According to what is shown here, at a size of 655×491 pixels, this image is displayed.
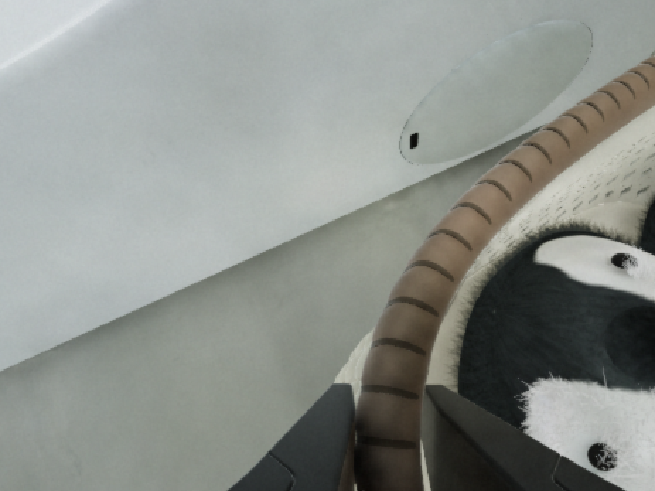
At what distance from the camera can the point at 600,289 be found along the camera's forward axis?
17.2cm

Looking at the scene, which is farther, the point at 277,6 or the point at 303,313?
the point at 303,313

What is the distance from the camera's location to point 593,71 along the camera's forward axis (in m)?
0.278

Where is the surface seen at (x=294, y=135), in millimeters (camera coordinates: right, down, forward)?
(-14, -48, 218)

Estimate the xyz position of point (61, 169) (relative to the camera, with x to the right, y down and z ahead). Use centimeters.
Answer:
(-9.5, -2.7, 17.9)

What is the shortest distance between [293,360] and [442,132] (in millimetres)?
172

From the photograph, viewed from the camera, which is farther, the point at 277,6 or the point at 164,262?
the point at 164,262

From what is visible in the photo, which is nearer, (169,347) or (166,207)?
(166,207)

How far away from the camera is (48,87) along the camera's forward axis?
14.6 cm

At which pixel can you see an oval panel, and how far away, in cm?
[508,82], 24.9 cm

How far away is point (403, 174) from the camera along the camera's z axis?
0.302 metres

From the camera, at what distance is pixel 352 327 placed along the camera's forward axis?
33.3 centimetres

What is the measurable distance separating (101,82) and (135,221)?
8.9 cm

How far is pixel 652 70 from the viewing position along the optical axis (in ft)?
0.382

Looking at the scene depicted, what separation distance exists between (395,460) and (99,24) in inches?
5.14

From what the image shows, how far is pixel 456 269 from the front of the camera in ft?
0.292

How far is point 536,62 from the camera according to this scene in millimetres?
243

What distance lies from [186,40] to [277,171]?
96mm
